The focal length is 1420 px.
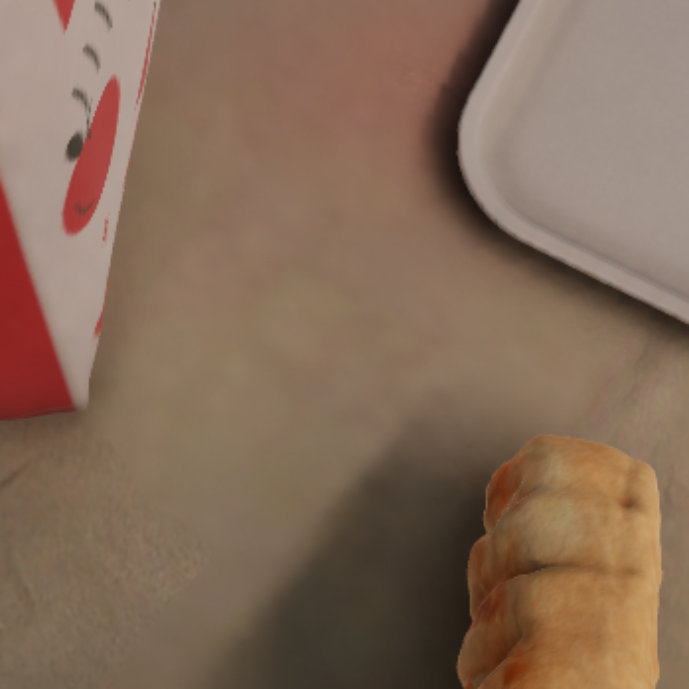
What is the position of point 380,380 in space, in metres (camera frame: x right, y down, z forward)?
(0.009, 0.009, 0.376)

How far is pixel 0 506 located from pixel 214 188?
100mm

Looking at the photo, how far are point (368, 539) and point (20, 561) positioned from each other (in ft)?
0.28

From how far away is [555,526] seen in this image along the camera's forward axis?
306 mm

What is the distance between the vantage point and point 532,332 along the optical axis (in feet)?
1.26

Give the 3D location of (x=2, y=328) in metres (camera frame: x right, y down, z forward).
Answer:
(-0.068, -0.003, 0.291)

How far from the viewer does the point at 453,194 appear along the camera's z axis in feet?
1.29

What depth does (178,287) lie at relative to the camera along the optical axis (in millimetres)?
380

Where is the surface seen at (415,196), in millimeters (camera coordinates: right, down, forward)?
(20, -41, 392)

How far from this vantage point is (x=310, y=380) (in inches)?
14.76

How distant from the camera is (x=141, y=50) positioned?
30.1cm

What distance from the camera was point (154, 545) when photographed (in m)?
0.36

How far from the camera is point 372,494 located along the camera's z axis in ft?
1.20

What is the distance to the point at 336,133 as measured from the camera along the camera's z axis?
0.40 m

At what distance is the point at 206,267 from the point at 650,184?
0.414 ft

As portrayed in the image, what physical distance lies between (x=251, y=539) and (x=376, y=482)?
1.37 inches
